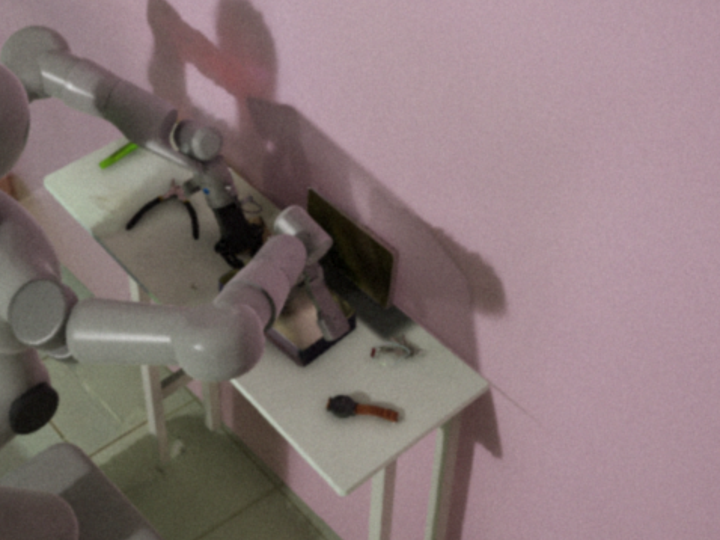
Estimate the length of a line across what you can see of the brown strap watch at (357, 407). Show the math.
Real size ≈ 12.1 cm
Endpoints: (327, 404), (399, 412)
Apparent size = √((399 - 327)² + (412 - 404)²) = 72 px
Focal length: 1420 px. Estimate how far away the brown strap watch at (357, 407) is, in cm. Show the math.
Distance from the camera = focal length · real size / apparent size = 1420 · 12.1 / 72 = 238.6 cm
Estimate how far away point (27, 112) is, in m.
2.133
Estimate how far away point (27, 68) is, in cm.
243.0
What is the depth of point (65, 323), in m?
2.091
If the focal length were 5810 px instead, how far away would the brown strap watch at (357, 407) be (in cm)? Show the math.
Distance from the camera = focal length · real size / apparent size = 5810 · 12.1 / 72 = 976.4 cm
